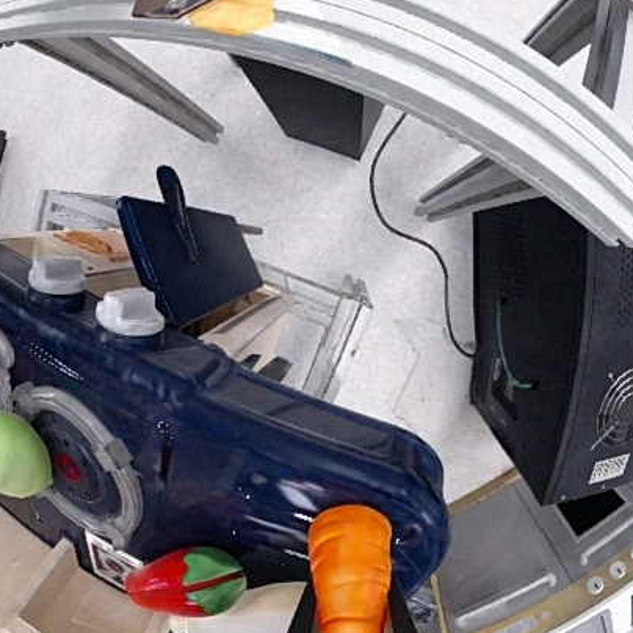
1. Along the approach axis only, how far from the fingertips to the knob at (71, 282)? No need to be exact.
3 cm
2. Looking through the gripper camera, what's the vertical distance between the gripper's aim line and the dark blue oven door at (217, 270)? No need to be exact.
up by 10 cm
3. For the knob at (71, 282), what's the left/right correction for the gripper? No need to be exact.
left by 12 cm
4. Please tell me how far I should go up or down in the gripper frame to center on the knob at (71, 282). No need to be exact.
up by 10 cm
5. tcp to the dark blue oven door at (217, 270) along the approach axis, how far
No need to be exact.
14 cm
